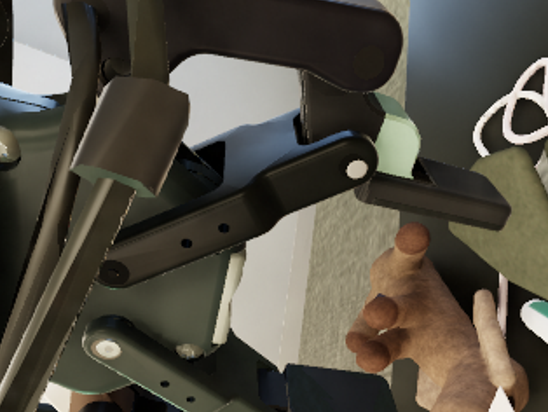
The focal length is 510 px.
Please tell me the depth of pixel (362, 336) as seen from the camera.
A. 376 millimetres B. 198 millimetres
A
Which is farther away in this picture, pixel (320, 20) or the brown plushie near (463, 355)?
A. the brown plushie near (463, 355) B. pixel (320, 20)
A
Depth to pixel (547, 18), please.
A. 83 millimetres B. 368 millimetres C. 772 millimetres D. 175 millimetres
B
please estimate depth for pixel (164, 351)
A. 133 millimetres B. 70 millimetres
A
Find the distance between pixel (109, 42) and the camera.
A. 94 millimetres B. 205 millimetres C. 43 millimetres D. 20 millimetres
A
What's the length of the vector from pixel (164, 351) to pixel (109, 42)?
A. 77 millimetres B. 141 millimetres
A
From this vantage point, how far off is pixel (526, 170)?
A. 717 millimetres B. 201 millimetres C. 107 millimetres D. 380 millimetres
B
